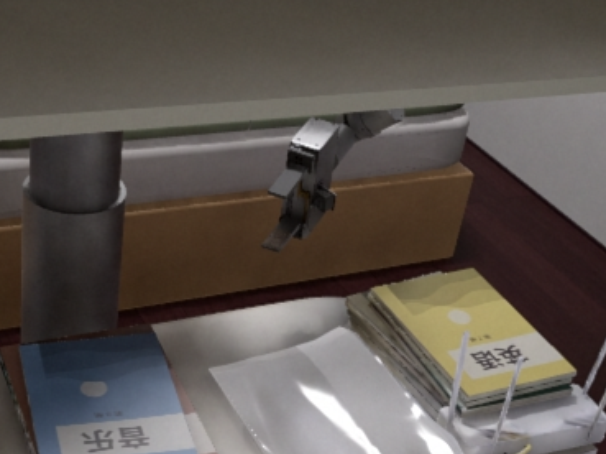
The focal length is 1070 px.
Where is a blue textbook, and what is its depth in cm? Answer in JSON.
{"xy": [112, 421], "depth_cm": 132.3}
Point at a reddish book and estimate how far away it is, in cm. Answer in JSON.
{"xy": [196, 428], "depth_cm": 134.5}
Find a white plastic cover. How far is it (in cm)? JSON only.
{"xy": [307, 425], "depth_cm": 138.6}
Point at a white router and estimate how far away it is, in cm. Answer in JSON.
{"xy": [509, 433], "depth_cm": 139.5}
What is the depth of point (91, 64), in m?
0.88
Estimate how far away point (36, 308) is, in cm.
168.6
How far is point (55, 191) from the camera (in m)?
1.58
